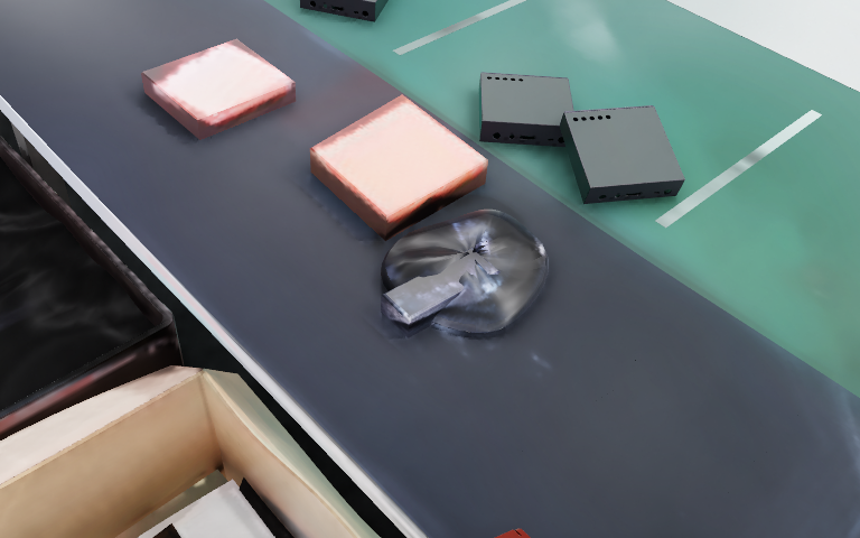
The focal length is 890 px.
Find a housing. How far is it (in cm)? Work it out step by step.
Position in the image: (603, 163)
Endpoints: (570, 158), (672, 149)
Size in pixels = √((672 − 570)² + (158 − 149)²) = 102 px
True size ≈ 11.2 cm
Distance = focal length × true size / size in pixels = 890 × 11.2 / 102 = 97.7 cm
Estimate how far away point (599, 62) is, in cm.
116.2
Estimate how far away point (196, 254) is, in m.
0.859
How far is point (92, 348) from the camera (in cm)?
114.3
